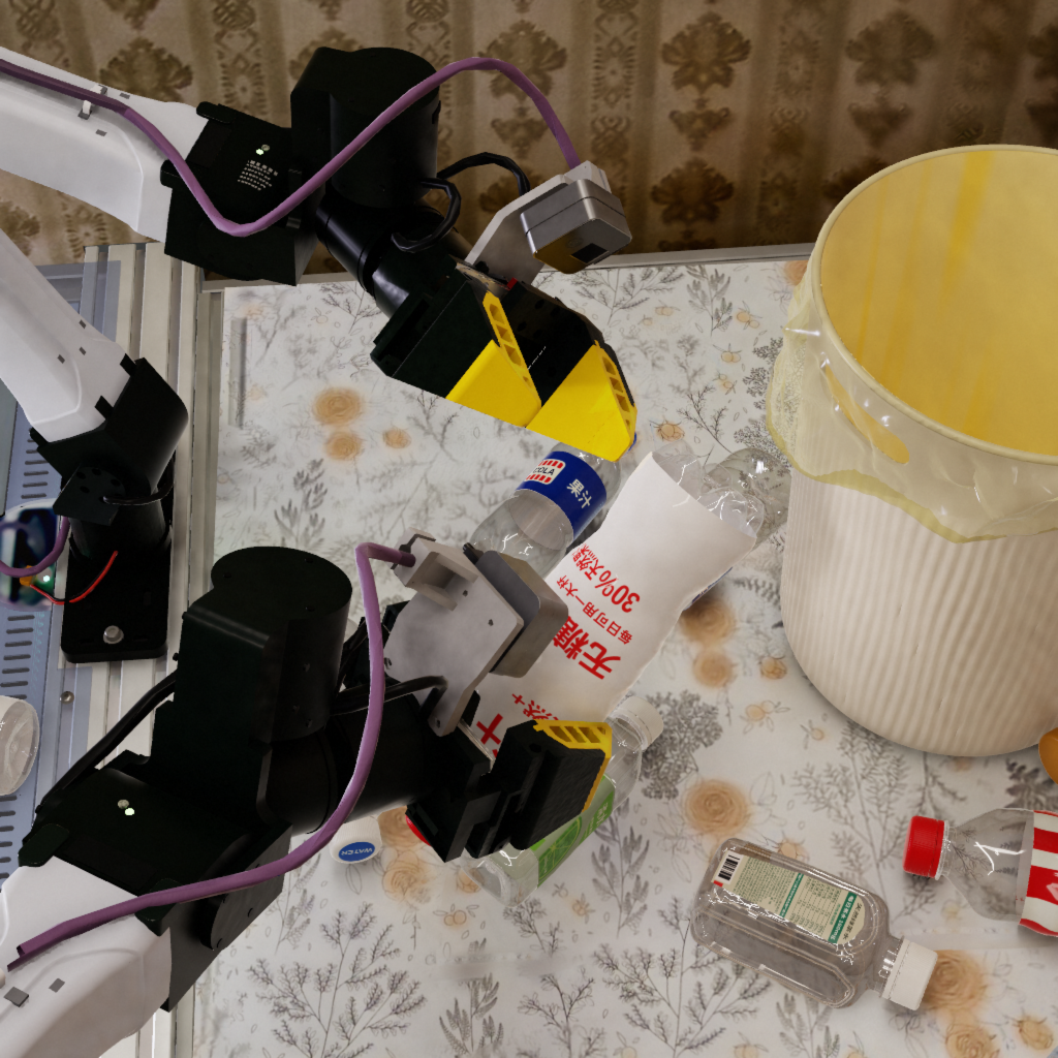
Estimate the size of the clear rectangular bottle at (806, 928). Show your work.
Actual size ≈ 11.6 cm
Opposite edges: (701, 879), (891, 968)
Size in the image = √((891 - 701)² + (968 - 879)²) = 210 px
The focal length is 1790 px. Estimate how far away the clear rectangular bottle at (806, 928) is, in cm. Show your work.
Distance = focal length · actual size / size in the image = 1790 · 11.6 / 210 = 98.9 cm
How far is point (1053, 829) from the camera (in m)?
1.059
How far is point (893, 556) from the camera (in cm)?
101.7
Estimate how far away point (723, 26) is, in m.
1.357
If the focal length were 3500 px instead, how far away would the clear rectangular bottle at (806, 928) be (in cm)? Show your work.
Distance = focal length · actual size / size in the image = 3500 · 11.6 / 210 = 193.3 cm
